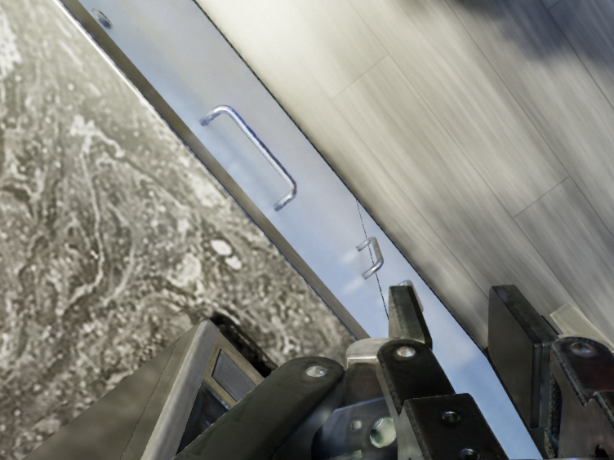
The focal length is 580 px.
fingertip distance (the point at (165, 357)) = 0.274m
left or right from the gripper to the point at (95, 180) = Left
the point at (95, 180) offset from the jaw tips along pointing direction = 0.240m
